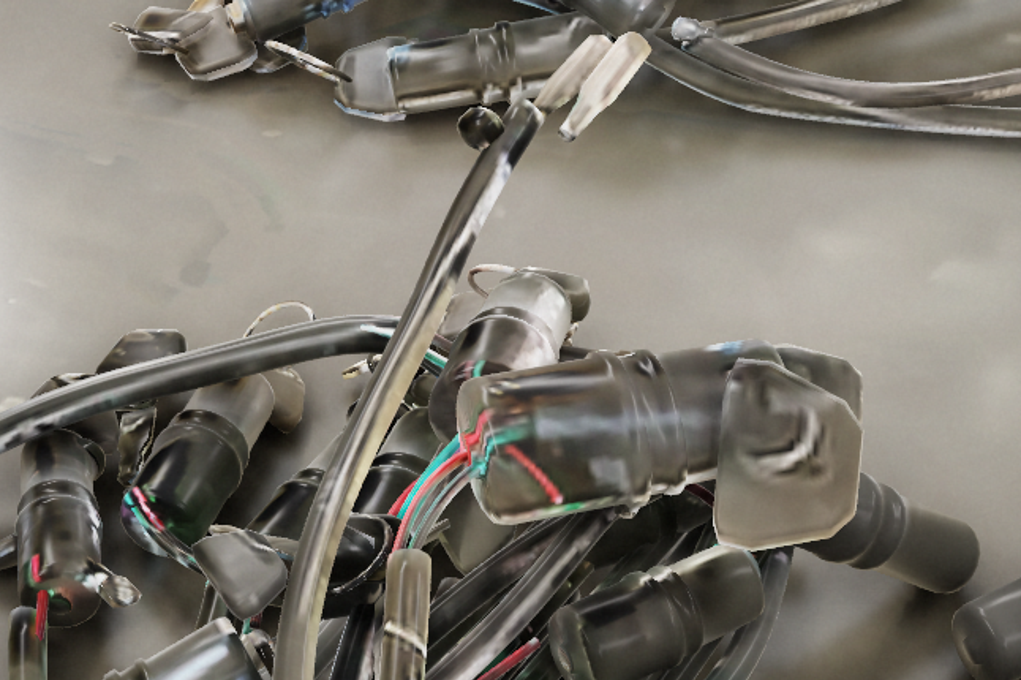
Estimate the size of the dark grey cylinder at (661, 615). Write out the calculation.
True span ≈ 5.3 cm
Opposite edges: (556, 667), (758, 568)
Span in pixels = √((758 − 556)² + (667 − 568)²) = 225 px
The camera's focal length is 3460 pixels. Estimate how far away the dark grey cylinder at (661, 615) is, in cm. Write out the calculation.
Depth = focal length × true span ÷ span in pixels = 3460 × 5.3 ÷ 225 = 81.5 cm
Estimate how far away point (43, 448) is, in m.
0.875
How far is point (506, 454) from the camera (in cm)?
76.2
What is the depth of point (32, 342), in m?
0.935
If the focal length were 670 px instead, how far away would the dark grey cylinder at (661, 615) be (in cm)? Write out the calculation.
Depth = focal length × true span ÷ span in pixels = 670 × 5.3 ÷ 225 = 15.8 cm
